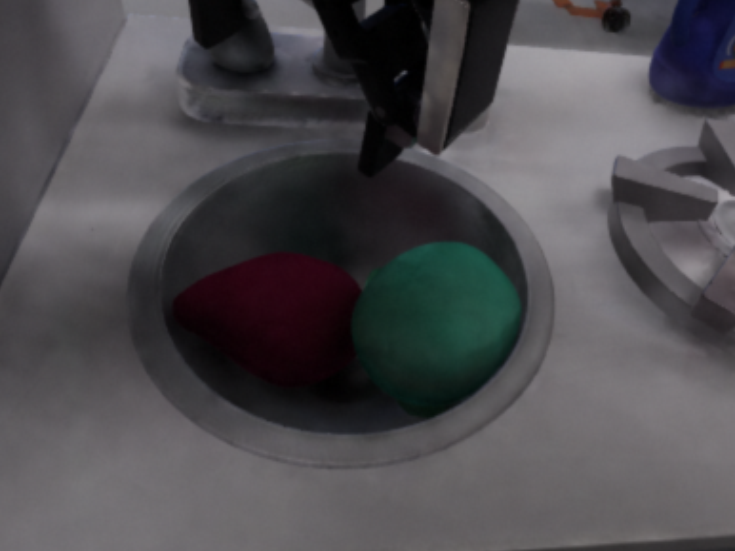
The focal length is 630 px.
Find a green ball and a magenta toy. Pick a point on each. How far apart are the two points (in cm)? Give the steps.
Green ball: pixel (408, 307), depth ~ 22.2 cm
Magenta toy: pixel (282, 302), depth ~ 24.2 cm
Difference in the image plane ~ 4.9 cm
Depth difference = 24.2 - 22.2 = 2.0 cm
Total distance = sqrt(difference in the image plane**2 + depth difference**2) = sqrt(4.9**2 + 2.0**2) = 5.3 cm
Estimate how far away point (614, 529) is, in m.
0.195
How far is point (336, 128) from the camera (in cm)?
31.5
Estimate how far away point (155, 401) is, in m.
0.202
